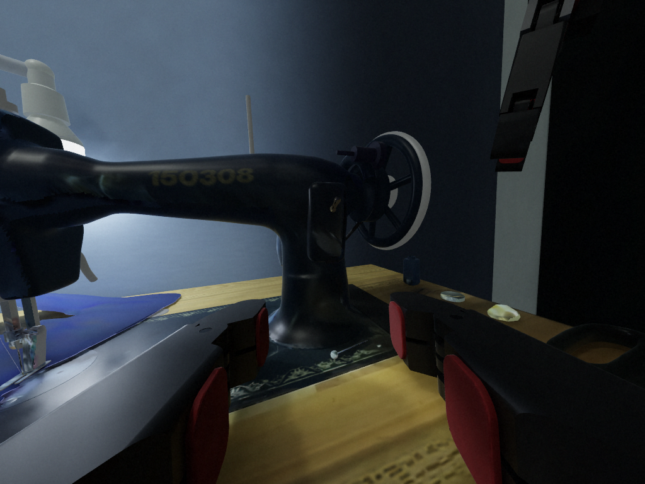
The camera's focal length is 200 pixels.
Camera-to-blue fabric at (x=129, y=311) range?
(1) 12 cm
(2) 51 cm
(3) 25 cm
(4) 104 cm
Answer: (3)
How far off is the dark sewing machine at (x=266, y=196) from whoever took this picture?
(1) 8 cm
(2) 76 cm
(3) 36 cm
(4) 17 cm
Answer: (4)
Report the depth value at the surface at (x=48, y=481).
(1) 12 cm
(2) 4 cm
(3) 7 cm
Answer: (2)
distance from camera to the sewing machine hand wheel at (x=385, y=195)?
(1) 41 cm
(2) 21 cm
(3) 11 cm
Answer: (2)
